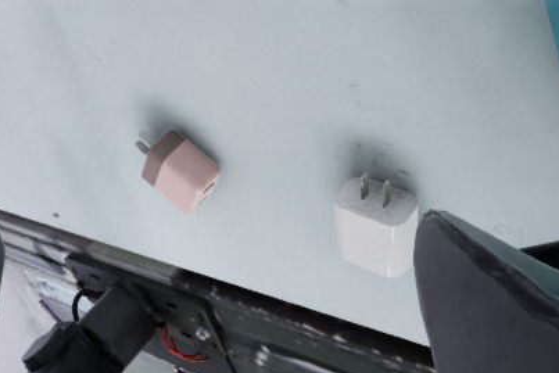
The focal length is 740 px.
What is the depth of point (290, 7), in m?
0.363
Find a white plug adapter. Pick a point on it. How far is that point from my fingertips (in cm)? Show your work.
Where the fingertips would meet: pixel (206, 200), depth ≈ 14.3 cm
White plug adapter: pixel (389, 230), depth ≈ 38.2 cm
Forward = object depth − fingertip depth = 38.2 − 14.3 = 23.9 cm
Right of the fingertips ≈ 9.1 cm
Down from the fingertips ≈ 1.6 cm
Distance = √(forward² + right² + down²) = √(23.9² + 9.1² + 1.6²) = 25.6 cm
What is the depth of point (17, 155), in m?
0.692
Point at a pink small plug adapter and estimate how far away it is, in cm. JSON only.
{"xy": [169, 153], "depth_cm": 48.2}
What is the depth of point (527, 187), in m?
0.344
